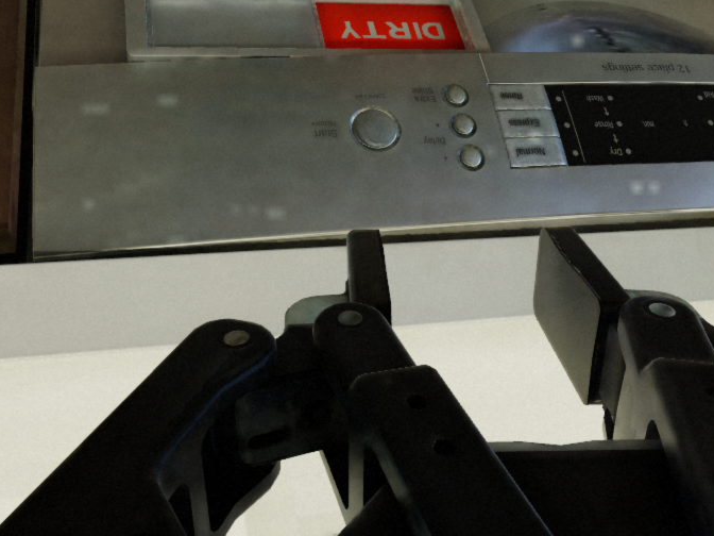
For alignment with the dirty sign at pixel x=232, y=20, the direction of travel is left.
For alignment with point x=122, y=190, the direction of travel is left.
For alignment with point x=530, y=260, the direction of travel is right.
Relative to where the jaws point in the wrist view, the dirty sign is 3.0 centimetres up.
